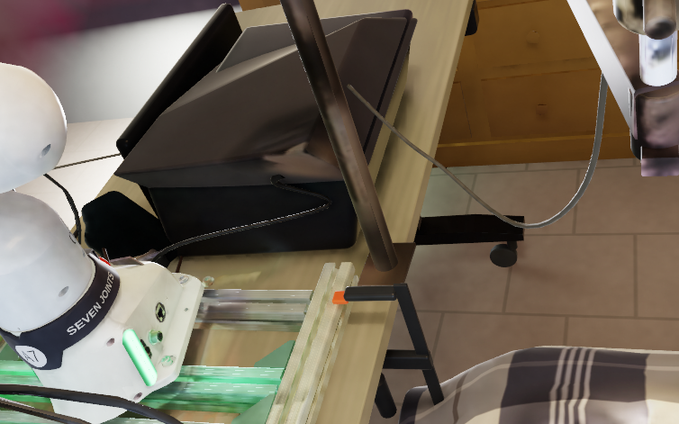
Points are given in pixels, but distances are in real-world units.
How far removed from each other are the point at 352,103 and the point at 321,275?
0.224 meters

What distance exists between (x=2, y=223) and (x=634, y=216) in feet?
5.677

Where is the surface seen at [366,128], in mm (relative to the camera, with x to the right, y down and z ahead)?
(35, -108, 917)

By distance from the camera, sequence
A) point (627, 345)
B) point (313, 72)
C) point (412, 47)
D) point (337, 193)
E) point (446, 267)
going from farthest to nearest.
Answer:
point (446, 267) → point (627, 345) → point (412, 47) → point (337, 193) → point (313, 72)

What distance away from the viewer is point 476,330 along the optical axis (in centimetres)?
182.8

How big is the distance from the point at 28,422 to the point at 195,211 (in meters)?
0.329

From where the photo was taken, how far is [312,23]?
690mm

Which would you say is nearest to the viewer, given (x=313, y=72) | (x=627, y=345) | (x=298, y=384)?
(x=313, y=72)

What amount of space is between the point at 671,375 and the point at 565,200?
1.369 metres

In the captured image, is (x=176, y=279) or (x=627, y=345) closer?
(x=176, y=279)

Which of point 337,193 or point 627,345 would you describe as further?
point 627,345

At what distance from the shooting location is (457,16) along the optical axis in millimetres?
1405

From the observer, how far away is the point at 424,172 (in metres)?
1.049

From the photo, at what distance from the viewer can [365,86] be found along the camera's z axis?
0.952 m

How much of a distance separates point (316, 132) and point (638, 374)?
455 mm

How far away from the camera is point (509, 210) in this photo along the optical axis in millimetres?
2142

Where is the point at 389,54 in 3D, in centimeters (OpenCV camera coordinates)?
(7.3, -23.0, 103.8)

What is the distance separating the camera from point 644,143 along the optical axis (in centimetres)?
28.9

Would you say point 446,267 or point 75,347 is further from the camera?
point 446,267

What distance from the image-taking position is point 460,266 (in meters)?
2.021

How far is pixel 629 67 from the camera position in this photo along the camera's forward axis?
28.7 cm

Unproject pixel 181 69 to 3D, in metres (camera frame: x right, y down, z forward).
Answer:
(-0.247, -0.222, 1.115)

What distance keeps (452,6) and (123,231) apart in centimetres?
81.4
